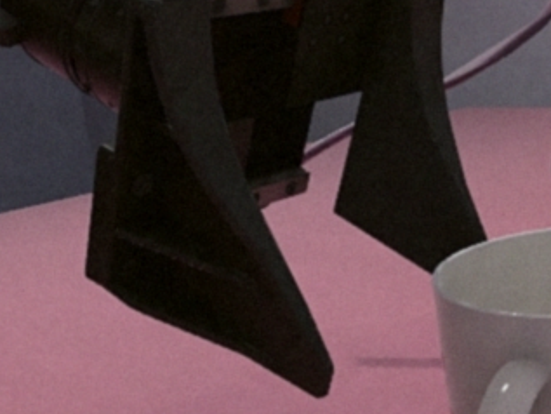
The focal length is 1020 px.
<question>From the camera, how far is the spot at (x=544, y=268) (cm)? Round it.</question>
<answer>~32 cm</answer>
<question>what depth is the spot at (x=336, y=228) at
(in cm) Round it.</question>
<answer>~89 cm</answer>
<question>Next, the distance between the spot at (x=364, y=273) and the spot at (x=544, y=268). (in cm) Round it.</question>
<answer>~42 cm</answer>
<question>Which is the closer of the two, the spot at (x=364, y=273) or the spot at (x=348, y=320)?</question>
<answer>the spot at (x=348, y=320)</answer>
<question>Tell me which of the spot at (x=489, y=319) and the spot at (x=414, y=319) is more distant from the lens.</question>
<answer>the spot at (x=414, y=319)</answer>
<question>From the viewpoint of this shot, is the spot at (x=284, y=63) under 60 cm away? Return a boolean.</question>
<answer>true</answer>
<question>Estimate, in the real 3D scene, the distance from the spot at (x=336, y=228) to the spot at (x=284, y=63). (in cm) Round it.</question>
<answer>~55 cm</answer>
